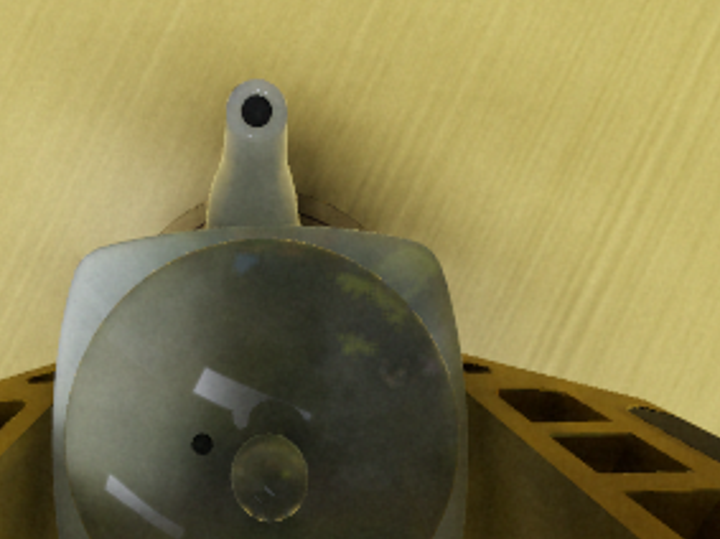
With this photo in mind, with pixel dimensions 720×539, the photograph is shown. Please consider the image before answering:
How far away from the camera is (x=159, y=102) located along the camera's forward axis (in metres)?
0.13

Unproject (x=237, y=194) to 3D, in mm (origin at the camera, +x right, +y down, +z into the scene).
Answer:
(-23, -14, 75)

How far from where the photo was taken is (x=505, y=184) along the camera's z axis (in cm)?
16.1

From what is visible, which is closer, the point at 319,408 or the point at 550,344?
the point at 319,408

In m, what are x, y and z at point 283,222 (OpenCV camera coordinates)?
(-0.017, -0.010, 0.085)

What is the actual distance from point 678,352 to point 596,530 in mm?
145

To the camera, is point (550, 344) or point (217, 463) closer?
point (217, 463)

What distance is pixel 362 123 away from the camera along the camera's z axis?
0.481 ft

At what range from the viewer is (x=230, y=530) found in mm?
54

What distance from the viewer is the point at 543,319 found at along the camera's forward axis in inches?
6.64

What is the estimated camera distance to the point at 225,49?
0.13 m

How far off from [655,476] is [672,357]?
0.442 ft

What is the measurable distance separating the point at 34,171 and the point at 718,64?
233 mm

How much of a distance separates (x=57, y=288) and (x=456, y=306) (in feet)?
0.44

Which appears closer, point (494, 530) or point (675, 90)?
point (494, 530)

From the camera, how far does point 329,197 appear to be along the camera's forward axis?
0.479ft

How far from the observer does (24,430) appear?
53 mm
